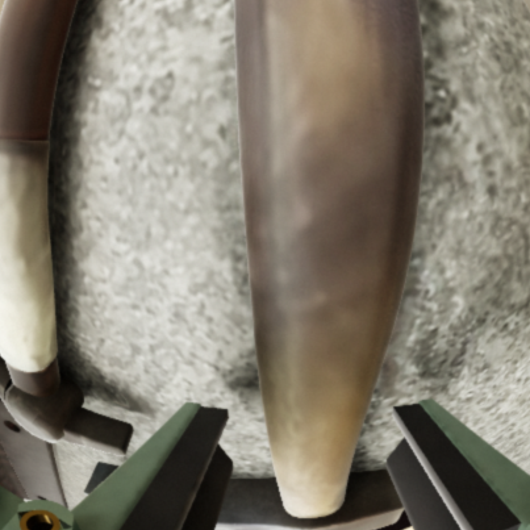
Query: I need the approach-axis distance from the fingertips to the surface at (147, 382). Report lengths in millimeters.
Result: approximately 13 mm
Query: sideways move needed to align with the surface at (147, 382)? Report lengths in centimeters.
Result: left: 5.2 cm
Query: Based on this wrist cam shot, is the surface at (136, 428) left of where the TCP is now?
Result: yes
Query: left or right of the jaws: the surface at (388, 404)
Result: right
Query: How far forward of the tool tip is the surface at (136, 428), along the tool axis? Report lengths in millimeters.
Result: approximately 23 mm
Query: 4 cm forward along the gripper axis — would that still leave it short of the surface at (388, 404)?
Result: no
